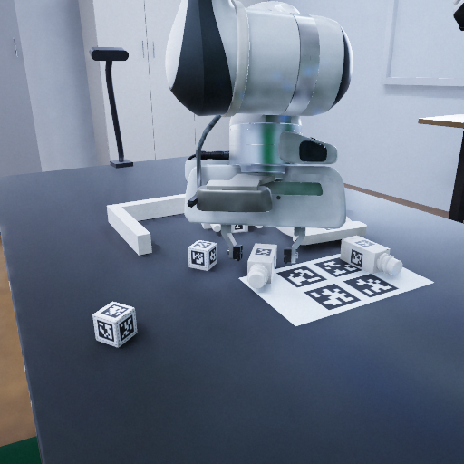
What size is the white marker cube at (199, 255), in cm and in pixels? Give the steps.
Physical size ≈ 4.0 cm
Opposite edges: (188, 255), (217, 255)
Apparent size = 217 − 188 = 29 px
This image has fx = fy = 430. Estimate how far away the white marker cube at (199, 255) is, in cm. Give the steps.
Depth = focal length × physical size / apparent size = 430 × 4.0 / 29 = 59.3 cm
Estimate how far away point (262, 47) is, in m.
0.378
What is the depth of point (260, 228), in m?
0.733
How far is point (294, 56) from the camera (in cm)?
38.6
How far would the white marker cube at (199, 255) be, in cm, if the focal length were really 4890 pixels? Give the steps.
Depth = focal length × physical size / apparent size = 4890 × 4.0 / 29 = 674.5 cm
